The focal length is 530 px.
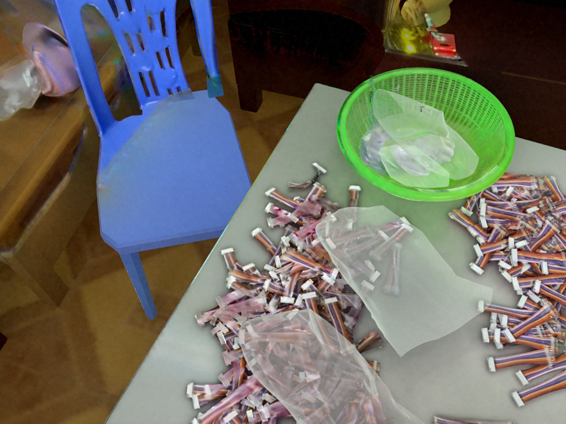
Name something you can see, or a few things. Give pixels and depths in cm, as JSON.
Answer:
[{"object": "capped wire strip", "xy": [519, 358], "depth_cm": 80.5}, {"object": "clear bags", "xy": [396, 114], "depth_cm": 97.3}, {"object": "clear plastic bag", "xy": [389, 262], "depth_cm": 84.5}, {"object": "crumpled clear bag", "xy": [397, 159], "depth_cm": 96.3}, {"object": "multicoloured wire strip", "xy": [549, 387], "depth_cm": 78.1}]

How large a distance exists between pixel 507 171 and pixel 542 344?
35.5cm

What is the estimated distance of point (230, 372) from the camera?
2.638 feet

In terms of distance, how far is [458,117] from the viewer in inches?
41.89

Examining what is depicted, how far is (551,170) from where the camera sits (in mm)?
1021

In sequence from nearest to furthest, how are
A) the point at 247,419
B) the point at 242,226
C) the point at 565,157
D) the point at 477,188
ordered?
the point at 247,419
the point at 477,188
the point at 242,226
the point at 565,157

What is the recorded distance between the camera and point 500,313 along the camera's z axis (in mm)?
845

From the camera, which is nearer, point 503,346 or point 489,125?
point 503,346

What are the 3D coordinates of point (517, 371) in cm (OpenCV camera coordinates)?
(35.3, 24.0, 79.5)

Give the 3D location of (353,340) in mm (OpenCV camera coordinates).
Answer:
(109, 199, 815)

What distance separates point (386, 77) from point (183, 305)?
1.918 feet

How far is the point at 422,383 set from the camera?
795 millimetres

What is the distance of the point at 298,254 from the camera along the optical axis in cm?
89.3

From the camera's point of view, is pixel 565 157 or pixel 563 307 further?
pixel 565 157

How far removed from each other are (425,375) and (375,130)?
50.5cm

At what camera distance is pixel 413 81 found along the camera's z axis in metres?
1.063

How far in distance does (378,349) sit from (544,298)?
11.11 inches

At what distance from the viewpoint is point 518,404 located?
767 millimetres
